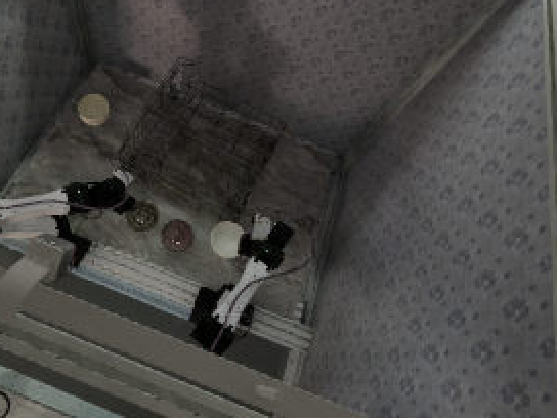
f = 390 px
From the viewpoint of this photo, point (373, 414) is 35.9 inches away.
The vector from point (371, 91) to point (41, 85) has a length of 47.0 inches.
From the camera's viewpoint, the closer of point (482, 210) and point (109, 42) is point (482, 210).
Measured from the camera, the farther of point (340, 416) and point (41, 85) is point (41, 85).
The camera sees point (474, 412) at a depth of 26.1 inches.
Measured from the camera, point (371, 91) is 54.7 inches away.
